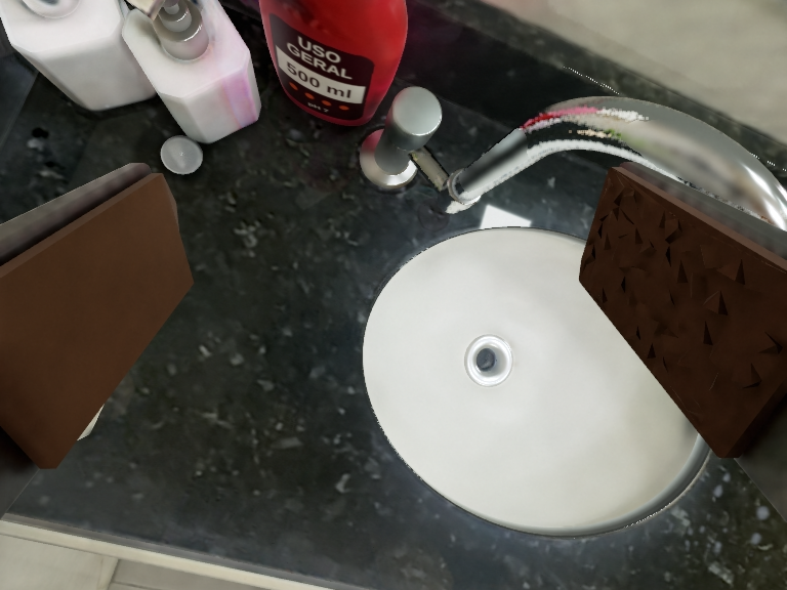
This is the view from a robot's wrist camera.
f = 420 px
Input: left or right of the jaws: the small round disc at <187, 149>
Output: Left.
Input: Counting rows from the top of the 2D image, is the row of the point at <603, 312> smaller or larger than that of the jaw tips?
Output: Larger.
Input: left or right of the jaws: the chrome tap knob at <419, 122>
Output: Right.
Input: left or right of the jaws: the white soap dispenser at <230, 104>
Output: Left.
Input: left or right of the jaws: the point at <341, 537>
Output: Left.
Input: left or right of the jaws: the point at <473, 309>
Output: Right.
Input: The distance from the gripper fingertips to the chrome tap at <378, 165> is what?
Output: 25.0 cm.
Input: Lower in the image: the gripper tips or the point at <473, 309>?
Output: The point at <473, 309>.
